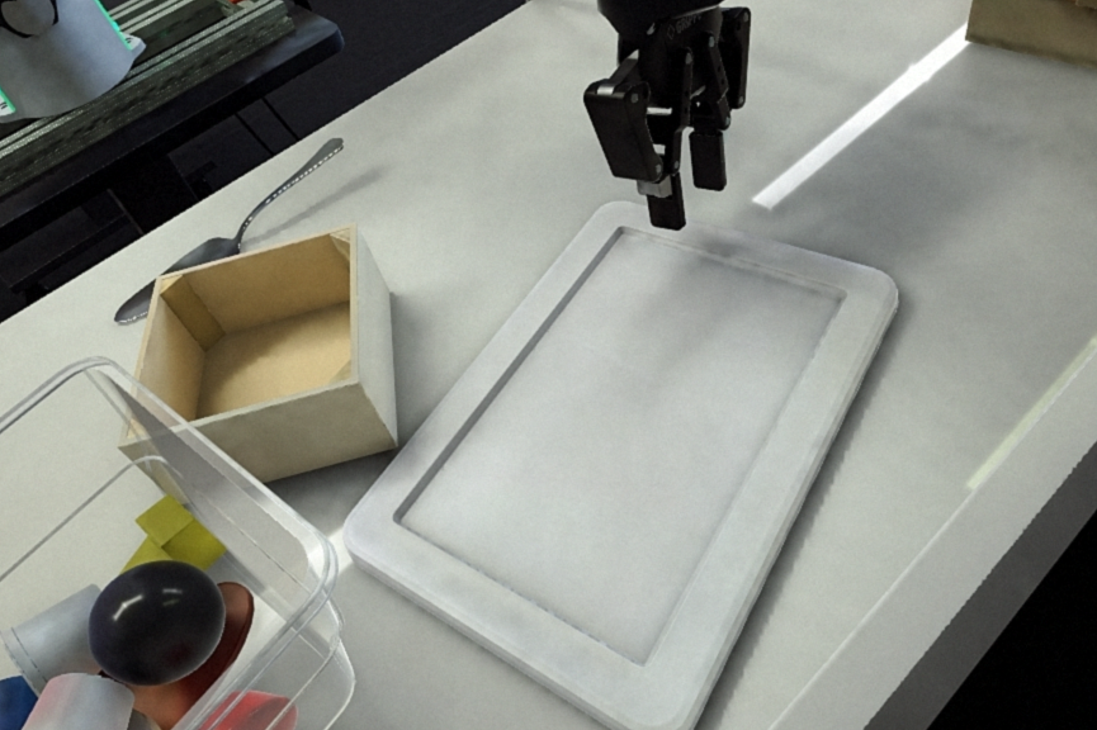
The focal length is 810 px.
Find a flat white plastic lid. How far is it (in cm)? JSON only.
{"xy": [732, 394], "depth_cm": 43.4}
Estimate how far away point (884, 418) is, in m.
0.417
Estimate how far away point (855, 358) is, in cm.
42.9
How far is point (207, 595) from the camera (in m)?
0.375
